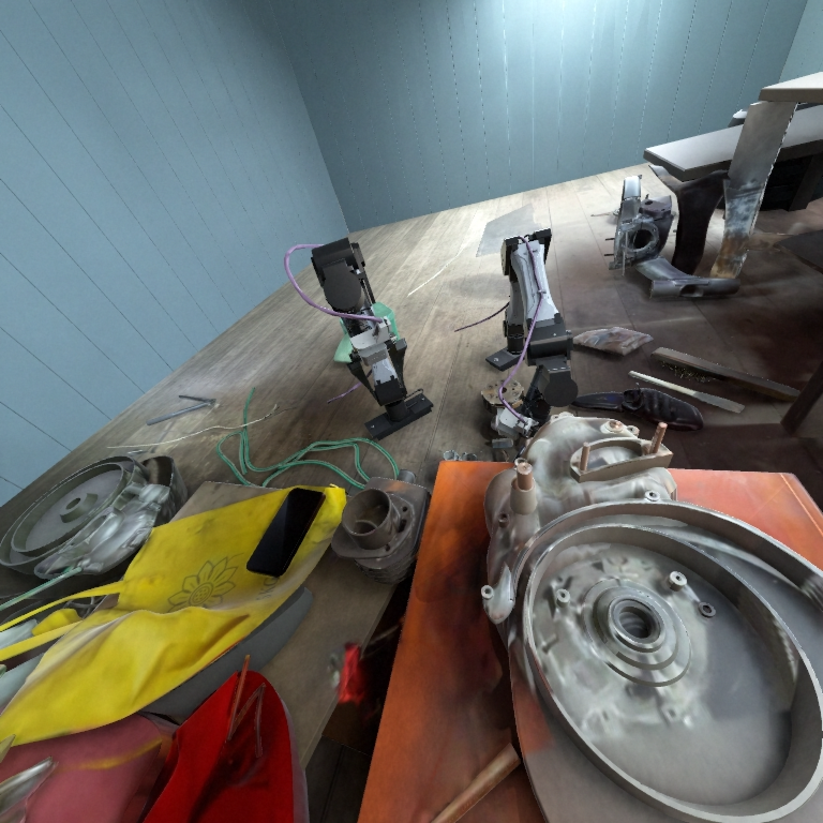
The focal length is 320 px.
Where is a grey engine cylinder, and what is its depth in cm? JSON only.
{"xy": [365, 539], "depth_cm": 43.2}
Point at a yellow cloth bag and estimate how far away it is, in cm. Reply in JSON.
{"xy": [162, 605], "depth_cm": 54.9}
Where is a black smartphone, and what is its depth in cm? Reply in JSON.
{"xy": [274, 538], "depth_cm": 59.1}
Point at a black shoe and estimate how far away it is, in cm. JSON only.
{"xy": [648, 410], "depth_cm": 74.1}
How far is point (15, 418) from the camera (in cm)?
123.7
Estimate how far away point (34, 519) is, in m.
0.777
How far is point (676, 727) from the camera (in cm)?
23.1
